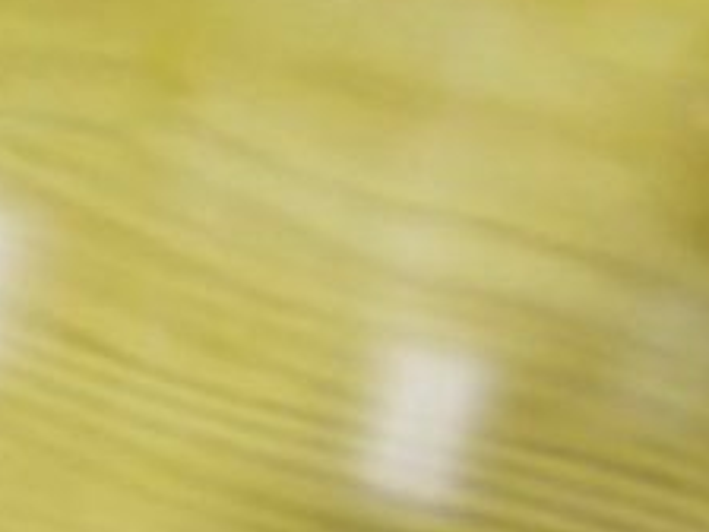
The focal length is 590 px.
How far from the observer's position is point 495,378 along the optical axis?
11.0 centimetres

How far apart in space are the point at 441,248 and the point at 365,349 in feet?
0.081

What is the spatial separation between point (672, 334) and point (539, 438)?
33 mm

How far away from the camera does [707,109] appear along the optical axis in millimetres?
111

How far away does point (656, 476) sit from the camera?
103 mm

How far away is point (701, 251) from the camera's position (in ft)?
0.352

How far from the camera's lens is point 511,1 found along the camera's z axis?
119 mm

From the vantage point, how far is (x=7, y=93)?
13.1 centimetres

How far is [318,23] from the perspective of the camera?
0.407ft

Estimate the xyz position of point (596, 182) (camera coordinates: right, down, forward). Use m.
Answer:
(0.049, -0.015, 0.112)

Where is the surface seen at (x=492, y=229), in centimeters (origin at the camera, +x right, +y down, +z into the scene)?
(2.9, -0.5, 11.4)

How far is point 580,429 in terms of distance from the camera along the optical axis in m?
0.106

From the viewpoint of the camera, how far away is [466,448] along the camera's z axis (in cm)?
10.9

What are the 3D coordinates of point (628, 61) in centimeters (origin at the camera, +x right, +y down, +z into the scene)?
(5.5, -3.7, 11.4)
